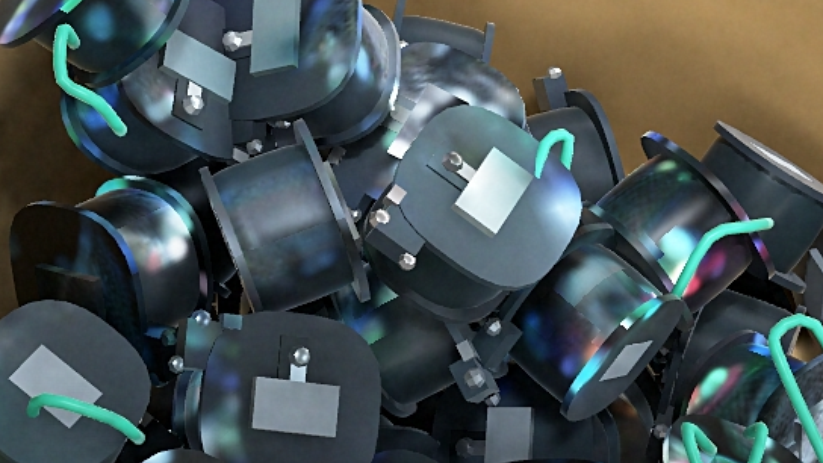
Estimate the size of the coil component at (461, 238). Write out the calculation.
True size ≈ 3.9 cm
Opposite edges: (418, 309), (526, 133)
Size in pixels = √((526 - 418)² + (309 - 133)²) = 206 px
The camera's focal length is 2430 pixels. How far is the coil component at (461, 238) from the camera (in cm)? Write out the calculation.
Depth = focal length · true size / size in pixels = 2430 · 3.9 / 206 = 46.0 cm
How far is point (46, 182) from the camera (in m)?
0.526
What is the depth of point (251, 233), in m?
0.448
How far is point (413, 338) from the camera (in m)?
0.467
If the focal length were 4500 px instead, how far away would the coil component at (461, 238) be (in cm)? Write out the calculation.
Depth = focal length · true size / size in pixels = 4500 · 3.9 / 206 = 85.2 cm
